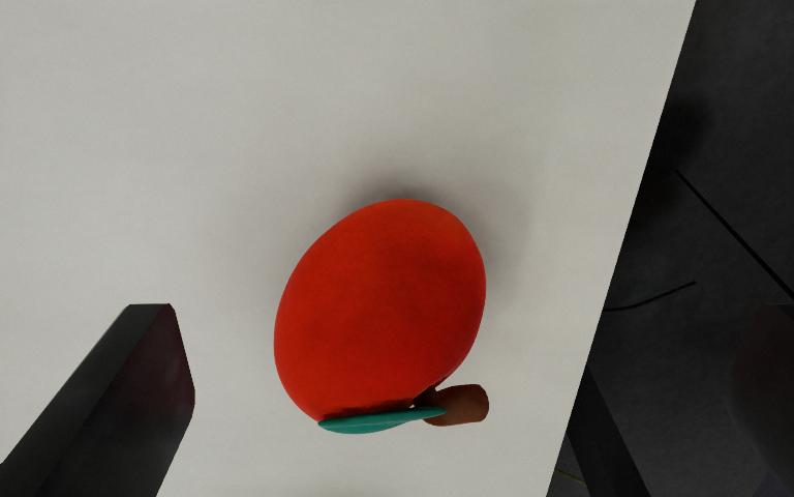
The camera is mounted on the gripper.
1. Up or down in my own frame, to aim at the red toy fruit?
a) up b) down
b
2. Up or down in my own frame, to aim at point (230,317)?
a) up b) down
b
3. For the red toy fruit, what's the left/right correction for the gripper?
a) right 2.5 centimeters b) left 2.5 centimeters
b
